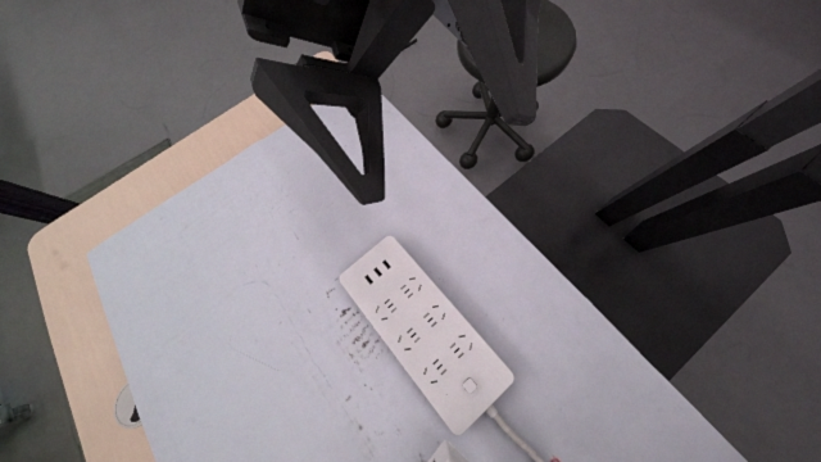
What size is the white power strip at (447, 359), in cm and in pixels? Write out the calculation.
Physical size ~ 22.7 cm
Opposite edges: (364, 254), (493, 416)
Size in the image = sqrt((493 - 364)**2 + (416 - 254)**2) = 207 px
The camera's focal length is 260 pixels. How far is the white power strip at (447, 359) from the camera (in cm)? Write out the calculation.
Distance = focal length * physical size / size in the image = 260 * 22.7 / 207 = 28.5 cm
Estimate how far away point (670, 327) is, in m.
0.623
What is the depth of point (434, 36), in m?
1.303
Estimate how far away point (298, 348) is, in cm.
32.2
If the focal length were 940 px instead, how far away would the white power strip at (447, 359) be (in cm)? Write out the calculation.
Distance = focal length * physical size / size in the image = 940 * 22.7 / 207 = 103.1 cm
